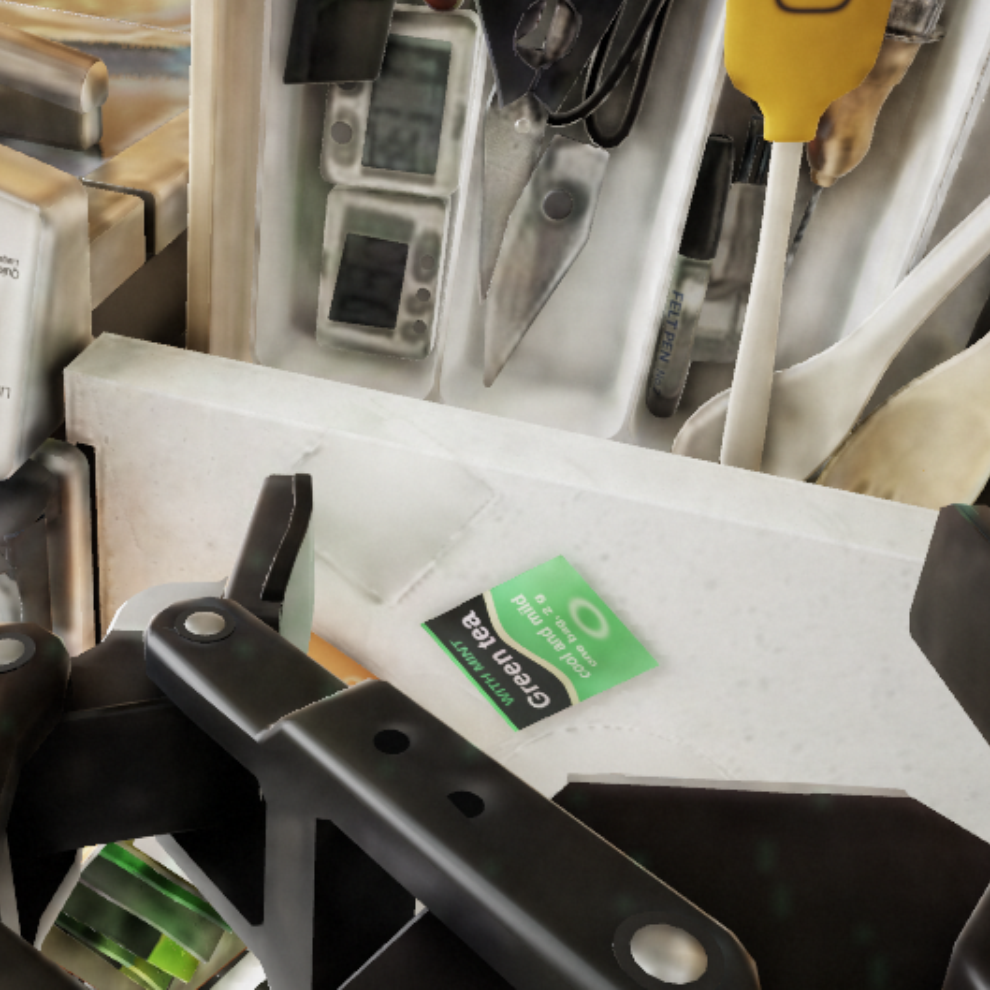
approx. length of the timer at column 397, row 247:
85 millimeters
the white plastic spoon at column 816, row 422 / the timer at column 397, row 247 distance:
209 millimeters
farther object (the white plastic spoon at column 816, row 422 | the spatula):
the white plastic spoon
required jaw opening for the timer at column 397, row 247:
59 millimeters
